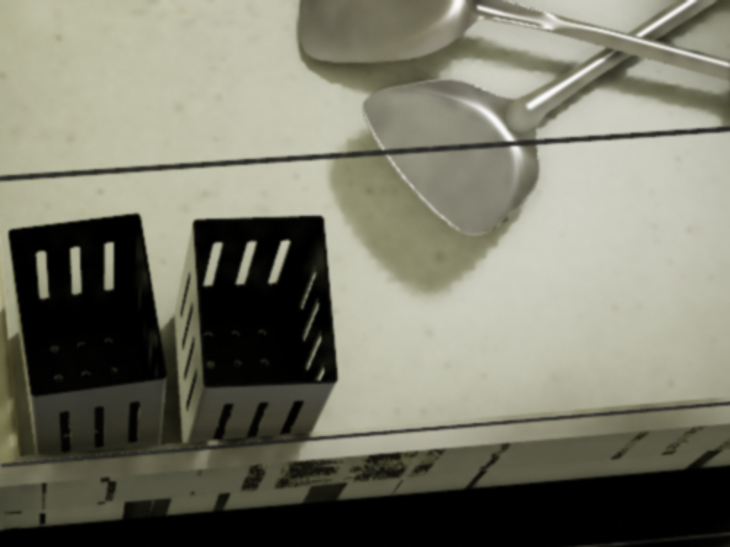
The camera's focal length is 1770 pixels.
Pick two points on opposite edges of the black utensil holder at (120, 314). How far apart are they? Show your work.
True size ≈ 6.2 cm
Edge pixels: (20, 345), (158, 327)
Apparent size = √((158 − 20)² + (345 − 327)²) = 139 px
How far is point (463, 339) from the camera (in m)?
0.937
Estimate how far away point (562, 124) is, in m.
0.981
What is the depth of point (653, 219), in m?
0.968
